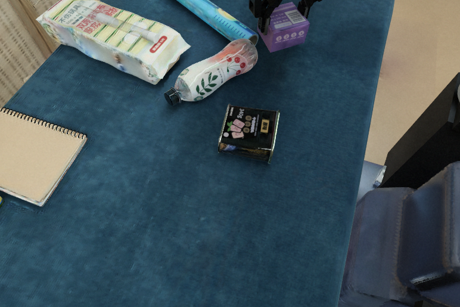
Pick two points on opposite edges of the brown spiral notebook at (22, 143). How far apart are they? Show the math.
Real span ≈ 15.7 cm
Edge pixels: (3, 191), (33, 117)
Apparent span = √((33 − 3)² + (191 − 117)²) = 80 px
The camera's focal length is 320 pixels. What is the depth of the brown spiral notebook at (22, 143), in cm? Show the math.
Depth = focal length × real span / apparent span = 320 × 15.7 / 80 = 62.8 cm
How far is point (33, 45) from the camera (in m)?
1.146
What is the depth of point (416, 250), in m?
0.567
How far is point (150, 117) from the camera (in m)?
0.641
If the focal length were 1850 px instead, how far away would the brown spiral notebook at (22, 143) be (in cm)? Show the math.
Depth = focal length × real span / apparent span = 1850 × 15.7 / 80 = 363.1 cm
